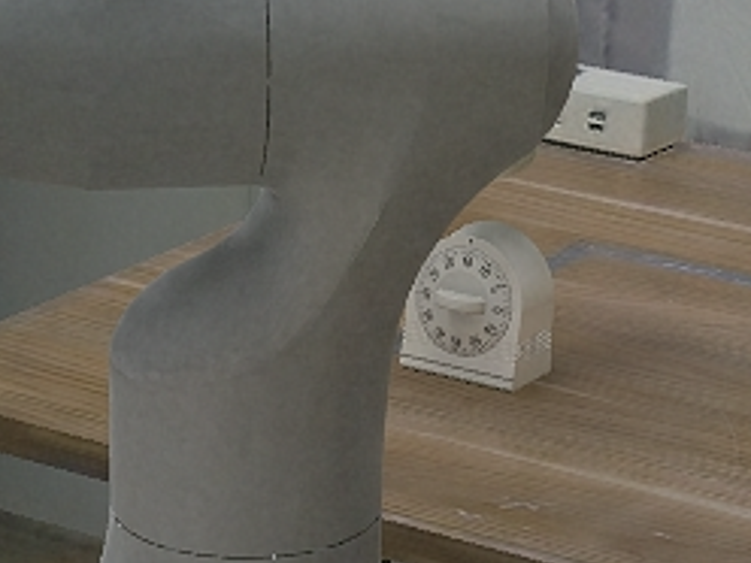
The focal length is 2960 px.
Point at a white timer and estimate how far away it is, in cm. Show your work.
Location: (473, 279)
Edges: (472, 384), (491, 221)
Size in pixels = sqrt((491 - 472)^2 + (384 - 221)^2) = 164 px
Actual size: about 9.7 cm
Distance from the camera = focal length * actual size / size in pixels = 2960 * 9.7 / 164 = 175.1 cm
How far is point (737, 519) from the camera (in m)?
1.577
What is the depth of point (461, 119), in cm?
111.7
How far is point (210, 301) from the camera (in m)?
1.144
